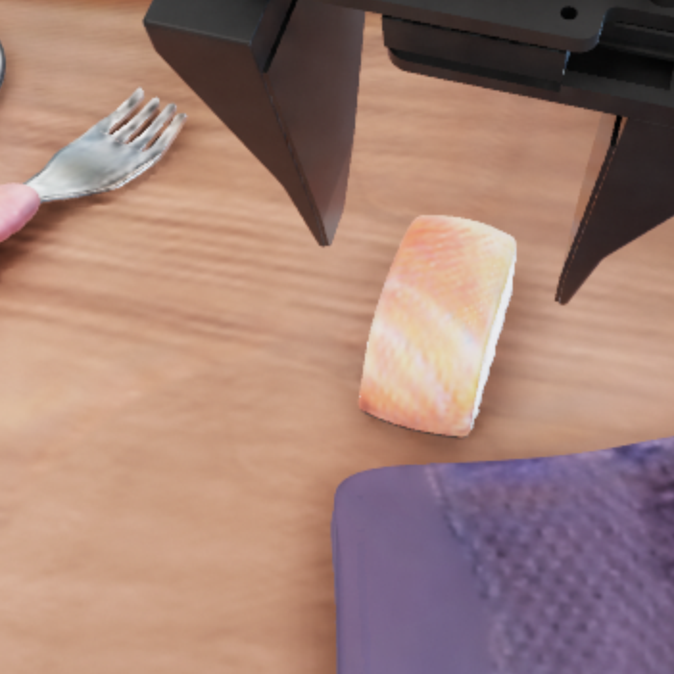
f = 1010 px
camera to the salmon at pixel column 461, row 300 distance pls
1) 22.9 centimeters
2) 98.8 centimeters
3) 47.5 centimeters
1)
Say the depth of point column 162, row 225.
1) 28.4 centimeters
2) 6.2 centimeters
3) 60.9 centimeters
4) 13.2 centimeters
1)
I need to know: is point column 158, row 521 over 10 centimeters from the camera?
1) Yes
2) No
1)
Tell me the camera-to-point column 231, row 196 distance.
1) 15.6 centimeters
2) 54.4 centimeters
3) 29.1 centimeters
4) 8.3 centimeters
3)
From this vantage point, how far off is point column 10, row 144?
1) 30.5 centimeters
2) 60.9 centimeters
1)
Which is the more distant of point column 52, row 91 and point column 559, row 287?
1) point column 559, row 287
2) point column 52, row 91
2)
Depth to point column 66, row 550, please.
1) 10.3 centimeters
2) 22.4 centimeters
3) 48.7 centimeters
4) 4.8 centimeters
2)
